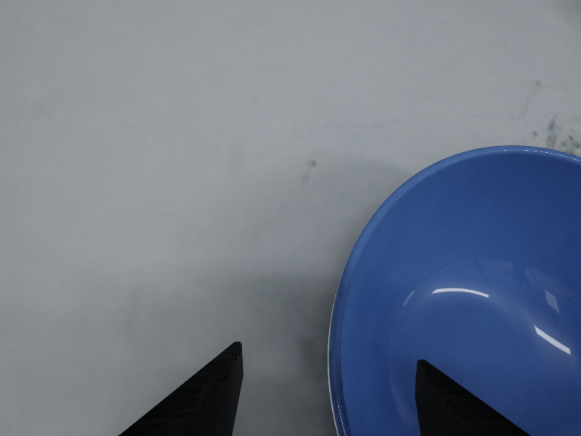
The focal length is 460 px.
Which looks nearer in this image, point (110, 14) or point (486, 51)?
point (110, 14)

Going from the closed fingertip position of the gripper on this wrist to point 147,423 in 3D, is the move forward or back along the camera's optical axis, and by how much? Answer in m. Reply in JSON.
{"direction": "back", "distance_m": 0.032}

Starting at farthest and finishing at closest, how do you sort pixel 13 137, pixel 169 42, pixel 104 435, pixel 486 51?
pixel 486 51 → pixel 169 42 → pixel 13 137 → pixel 104 435

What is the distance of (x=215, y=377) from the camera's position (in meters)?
0.102

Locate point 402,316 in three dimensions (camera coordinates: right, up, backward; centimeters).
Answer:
(4.2, -3.7, -17.2)

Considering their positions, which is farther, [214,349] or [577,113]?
[577,113]

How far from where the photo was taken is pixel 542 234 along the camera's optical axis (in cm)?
16.8

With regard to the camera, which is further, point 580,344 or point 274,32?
point 274,32

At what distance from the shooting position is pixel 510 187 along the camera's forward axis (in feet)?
0.510

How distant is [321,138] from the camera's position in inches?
8.08

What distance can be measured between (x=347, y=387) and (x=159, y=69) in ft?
0.504

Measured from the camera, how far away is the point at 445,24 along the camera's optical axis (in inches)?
9.37

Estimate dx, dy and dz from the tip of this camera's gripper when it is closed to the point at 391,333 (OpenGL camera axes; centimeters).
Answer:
(2.8, -0.3, -5.3)

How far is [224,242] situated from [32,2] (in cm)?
13.8

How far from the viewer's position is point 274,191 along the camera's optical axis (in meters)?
0.194

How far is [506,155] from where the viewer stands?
0.460 ft

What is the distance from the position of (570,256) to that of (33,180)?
205 millimetres

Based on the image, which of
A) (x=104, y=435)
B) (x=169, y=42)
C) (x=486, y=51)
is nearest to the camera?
(x=104, y=435)

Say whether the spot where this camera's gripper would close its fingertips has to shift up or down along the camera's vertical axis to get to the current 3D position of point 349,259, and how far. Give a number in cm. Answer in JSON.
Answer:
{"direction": "up", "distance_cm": 2.9}

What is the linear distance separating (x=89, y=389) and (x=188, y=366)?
0.106 feet

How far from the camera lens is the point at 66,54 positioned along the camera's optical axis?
0.671 feet

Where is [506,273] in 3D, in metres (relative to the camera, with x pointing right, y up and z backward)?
(0.086, -0.022, -0.179)

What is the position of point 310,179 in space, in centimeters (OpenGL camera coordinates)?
(0.9, 1.7, -19.8)

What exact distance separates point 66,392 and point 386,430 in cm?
10.7

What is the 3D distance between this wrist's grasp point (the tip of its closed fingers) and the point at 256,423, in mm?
60

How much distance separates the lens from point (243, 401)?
0.540 ft

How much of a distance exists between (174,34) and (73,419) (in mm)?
161
